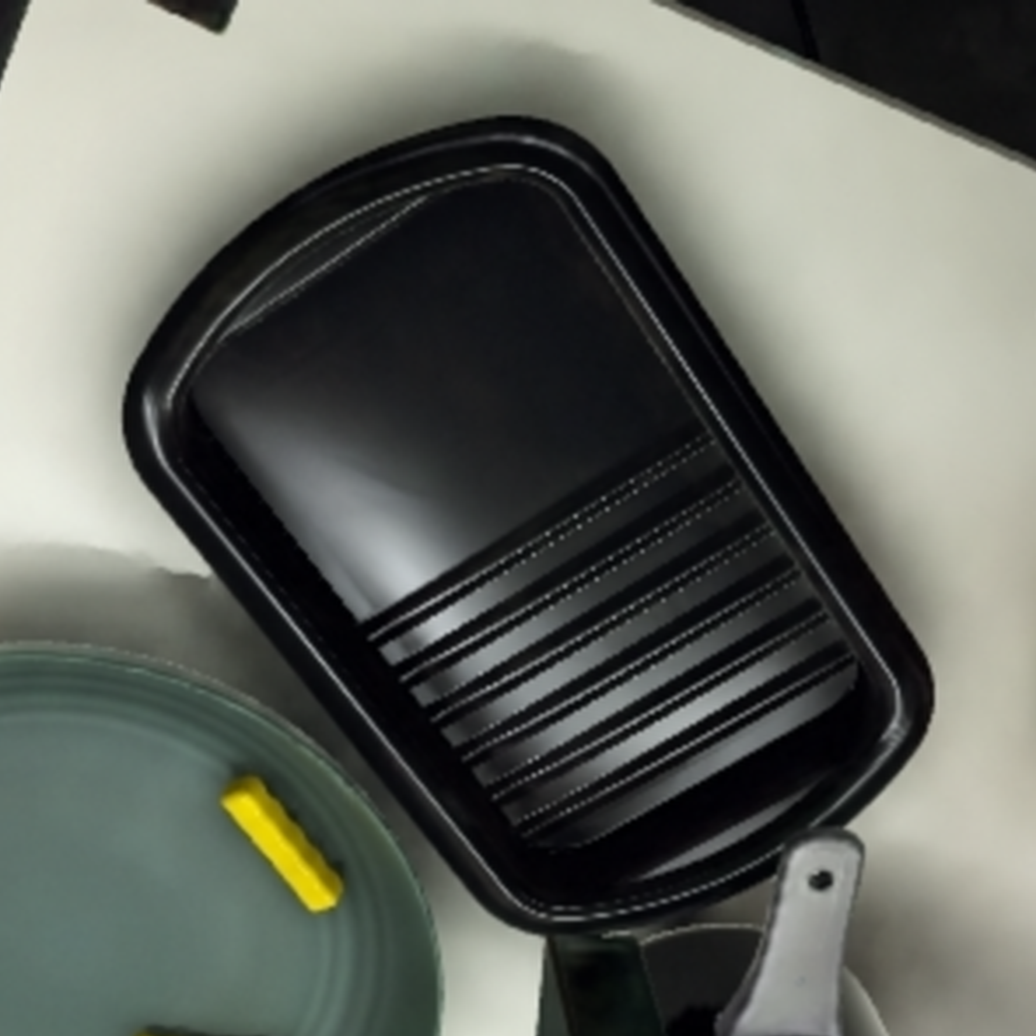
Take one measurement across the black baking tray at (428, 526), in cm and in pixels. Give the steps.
True size ≈ 15.3 cm
Edge pixels: (305, 685), (751, 388)
Size in the image = √((751 - 305)² + (685 - 388)²) = 536 px
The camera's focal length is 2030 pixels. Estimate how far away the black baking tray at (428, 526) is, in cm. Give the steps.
Depth = focal length × true size / size in the image = 2030 × 15.3 / 536 = 57.9 cm
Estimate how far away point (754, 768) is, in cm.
63.6
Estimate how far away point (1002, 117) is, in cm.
128.4
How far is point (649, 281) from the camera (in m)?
0.54
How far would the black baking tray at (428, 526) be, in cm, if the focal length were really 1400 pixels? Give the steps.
Depth = focal length × true size / size in the image = 1400 × 15.3 / 536 = 40.0 cm
